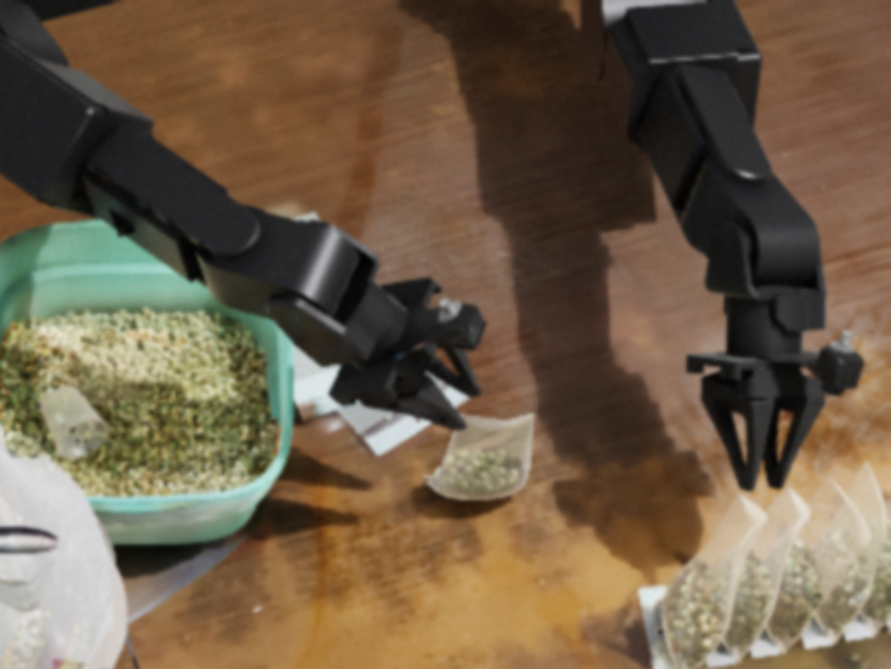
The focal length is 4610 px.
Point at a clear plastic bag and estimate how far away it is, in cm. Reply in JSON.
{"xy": [489, 474], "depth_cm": 354.0}
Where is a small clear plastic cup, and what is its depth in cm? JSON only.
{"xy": [65, 414], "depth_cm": 354.1}
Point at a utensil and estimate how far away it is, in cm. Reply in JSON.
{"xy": [27, 545], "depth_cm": 324.1}
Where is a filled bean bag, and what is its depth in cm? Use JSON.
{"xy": [701, 601], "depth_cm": 348.2}
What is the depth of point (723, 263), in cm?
343.0
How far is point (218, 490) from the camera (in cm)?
351.3
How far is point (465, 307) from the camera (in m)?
3.360
